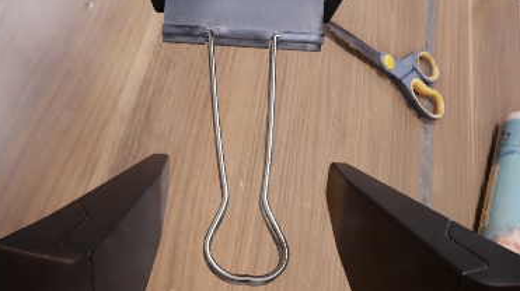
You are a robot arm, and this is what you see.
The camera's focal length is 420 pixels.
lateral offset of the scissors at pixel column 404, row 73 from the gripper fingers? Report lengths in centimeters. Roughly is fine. right: 20 centimeters
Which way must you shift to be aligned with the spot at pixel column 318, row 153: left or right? right
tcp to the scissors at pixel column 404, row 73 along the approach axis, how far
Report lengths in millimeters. approx. 363 millimeters
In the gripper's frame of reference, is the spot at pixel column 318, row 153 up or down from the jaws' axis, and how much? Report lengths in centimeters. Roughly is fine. down: 12 centimeters
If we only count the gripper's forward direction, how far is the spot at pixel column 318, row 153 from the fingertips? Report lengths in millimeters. approx. 258 millimeters
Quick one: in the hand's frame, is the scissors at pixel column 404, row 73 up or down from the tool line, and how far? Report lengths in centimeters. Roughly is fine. down: 7 centimeters
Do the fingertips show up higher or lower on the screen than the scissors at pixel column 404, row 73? lower
